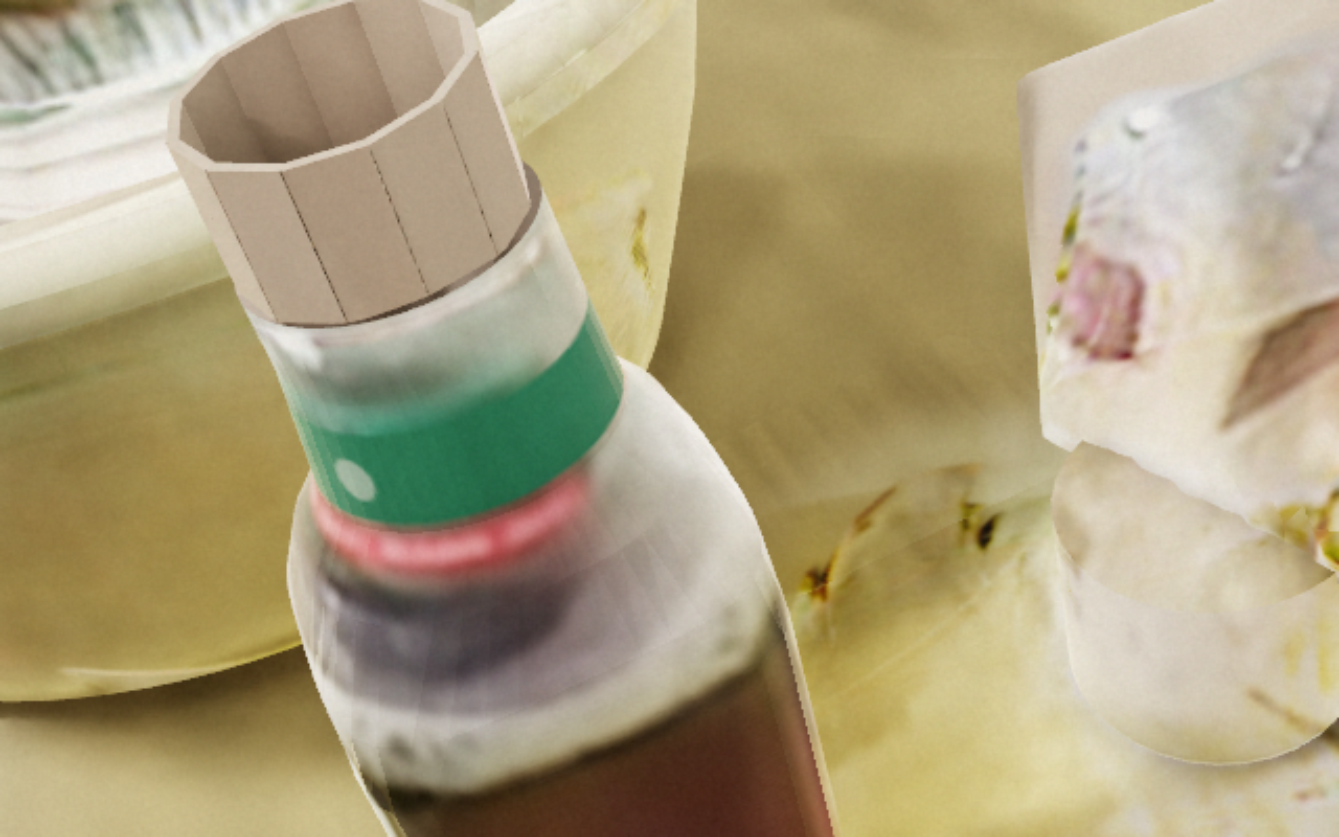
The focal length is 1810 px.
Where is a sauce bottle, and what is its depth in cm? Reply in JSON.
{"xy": [411, 241], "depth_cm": 18.6}
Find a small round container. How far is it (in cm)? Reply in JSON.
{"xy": [1222, 649], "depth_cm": 31.3}
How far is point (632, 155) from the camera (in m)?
0.376
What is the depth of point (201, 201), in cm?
19.0
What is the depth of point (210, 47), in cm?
46.0
